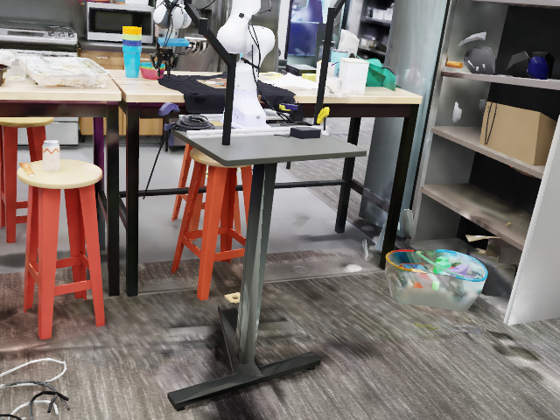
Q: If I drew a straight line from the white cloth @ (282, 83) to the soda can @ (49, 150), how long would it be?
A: 1.17 meters.
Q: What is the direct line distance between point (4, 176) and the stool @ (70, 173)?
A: 1.00 meters.
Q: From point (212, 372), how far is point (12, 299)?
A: 1.06 meters.
